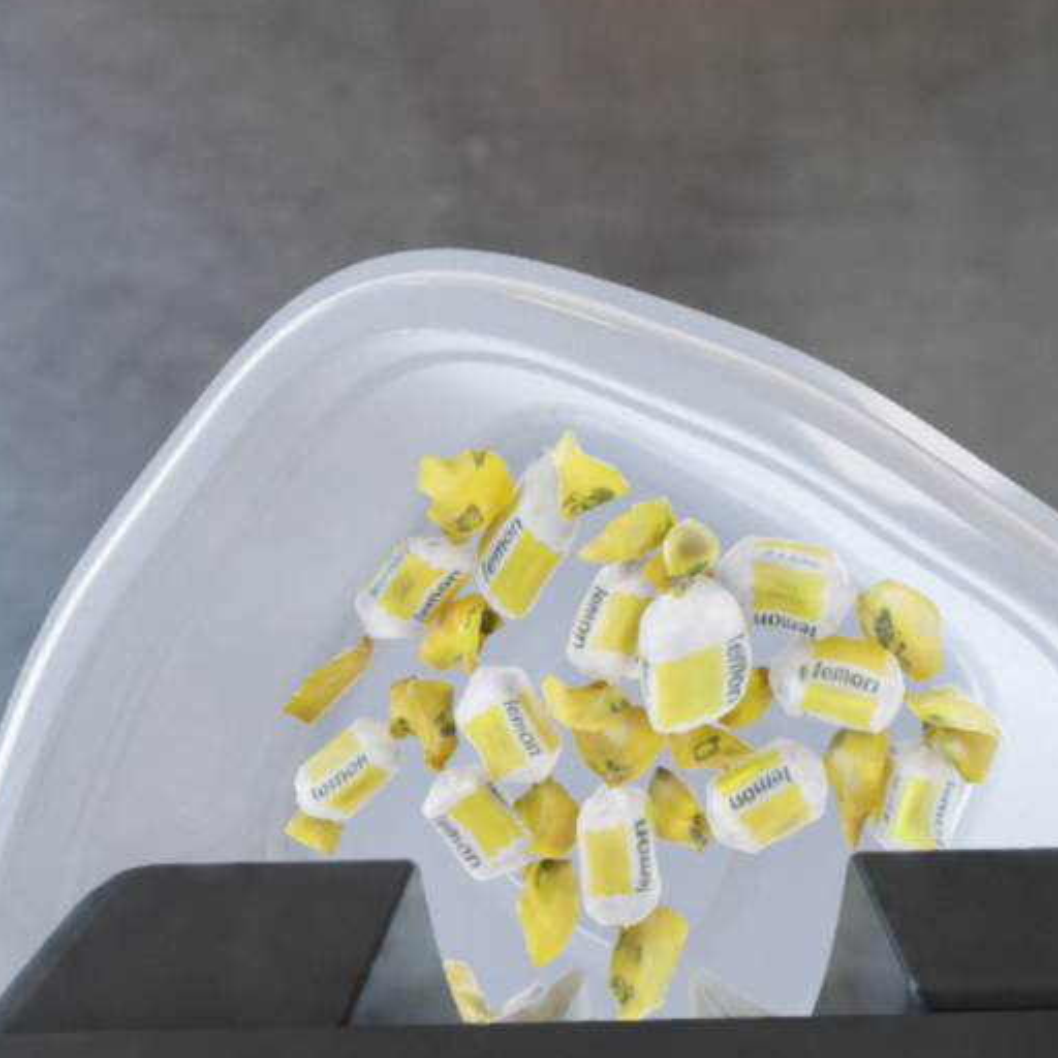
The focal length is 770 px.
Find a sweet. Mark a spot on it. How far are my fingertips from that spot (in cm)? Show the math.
Where the fingertips would meet: pixel (638, 989), depth ≈ 13.9 cm
Sweet: pixel (649, 949), depth ≈ 15.4 cm
Forward = object depth − fingertip depth = 15.4 − 13.9 = 1.5 cm
Right of the fingertips ≈ 0.2 cm
Down from the fingertips ≈ 0.2 cm
Total distance = √(forward² + right² + down²) = √(1.5² + 0.2² + 0.2²) = 1.5 cm
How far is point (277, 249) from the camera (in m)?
0.178
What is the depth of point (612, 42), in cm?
16.9
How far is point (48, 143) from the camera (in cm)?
18.6
